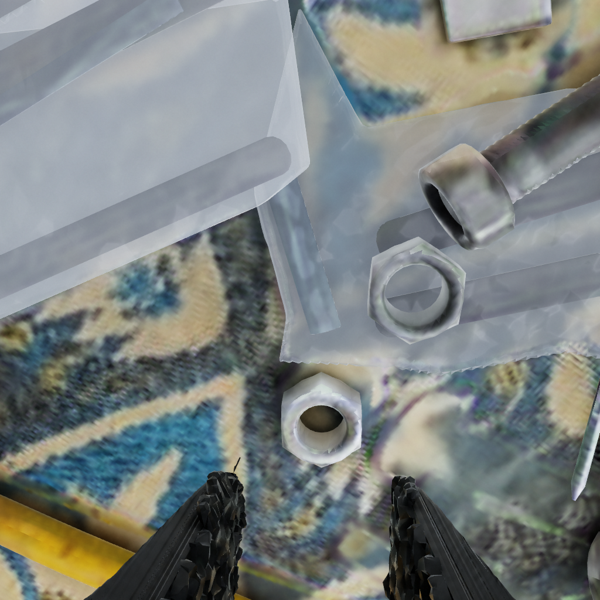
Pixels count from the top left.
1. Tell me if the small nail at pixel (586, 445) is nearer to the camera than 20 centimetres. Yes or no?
yes
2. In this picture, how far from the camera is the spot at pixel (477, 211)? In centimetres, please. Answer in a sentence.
The spot at pixel (477, 211) has a depth from the camera of 8.7 centimetres.
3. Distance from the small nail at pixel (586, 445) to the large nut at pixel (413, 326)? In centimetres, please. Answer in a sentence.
Going straight from the large nut at pixel (413, 326) to the small nail at pixel (586, 445) covers 4.2 centimetres.
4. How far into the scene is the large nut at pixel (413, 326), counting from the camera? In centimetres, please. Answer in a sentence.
The distance from the camera to the large nut at pixel (413, 326) is 10.0 centimetres.
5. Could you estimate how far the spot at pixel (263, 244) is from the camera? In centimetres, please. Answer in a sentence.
Along the camera's viewing axis, the spot at pixel (263, 244) is 11.2 centimetres out.
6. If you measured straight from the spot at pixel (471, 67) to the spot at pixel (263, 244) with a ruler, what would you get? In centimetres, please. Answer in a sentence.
Measured in 3D, the distance from the spot at pixel (471, 67) to the spot at pixel (263, 244) is 4.9 centimetres.
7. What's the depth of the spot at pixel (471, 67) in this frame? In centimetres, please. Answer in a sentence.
From the viewpoint of this photo, the spot at pixel (471, 67) is 10.3 centimetres away.
